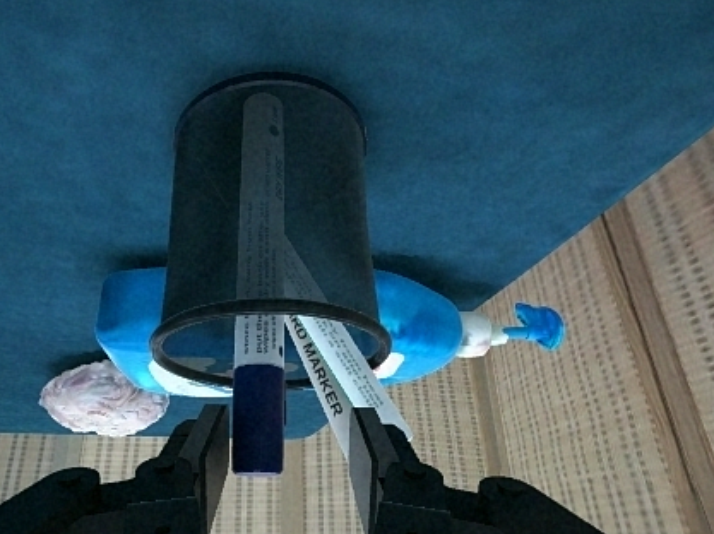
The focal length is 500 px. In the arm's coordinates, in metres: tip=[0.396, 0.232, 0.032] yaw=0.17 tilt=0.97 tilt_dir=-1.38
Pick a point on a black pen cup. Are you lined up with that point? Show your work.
Black pen cup: pixel (228, 254)
Going straight down, the gripper lands at: (286, 110)
Offset right in the picture ≈ -0.019 m
Offset up in the picture ≈ 0.014 m, ignoring height (the point only appears below the landing spot because of the viewpoint)
Picture right, in the arm's axes = (cos(yaw), sin(yaw)) = (cos(0.17), sin(0.17)) = (0.986, 0.169)
Picture up, in the arm's axes = (-sin(yaw), cos(yaw)) = (-0.169, 0.986)
Move = offset right × picture right + offset up × picture up = -0.019 × (0.986, 0.169) + 0.014 × (-0.169, 0.986) = (-0.021, 0.011) m
Goal = tip + move = (0.396, 0.232) + (-0.021, 0.011) = (0.375, 0.243) m
Distance to move = √((-0.021)² + 0.011²) = 0.024 m
Lined up (within 0.02 m)? 0.024 ≥ 0.02, so no
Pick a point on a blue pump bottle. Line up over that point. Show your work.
Blue pump bottle: pixel (415, 339)
Going straight down, the gripper lands at: (286, 110)
Offset right in the picture ≈ 0.077 m
Offset up in the picture ≈ -0.131 m
Picture right, in the arm's axes = (cos(yaw), sin(yaw)) = (cos(0.17), sin(0.17)) = (0.986, 0.169)
Picture up, in the arm's axes = (-sin(yaw), cos(yaw)) = (-0.169, 0.986)
Move = offset right × picture right + offset up × picture up = 0.077 × (0.986, 0.169) + (-0.131) × (-0.169, 0.986) = (0.098, -0.116) m
Goal = tip + move = (0.396, 0.232) + (0.098, -0.116) = (0.494, 0.116) m
Distance to move = √(0.098² + (-0.116)²) = 0.152 m
Lined up before the move (within 0.02 m)? 0.152 ≥ 0.02, so no
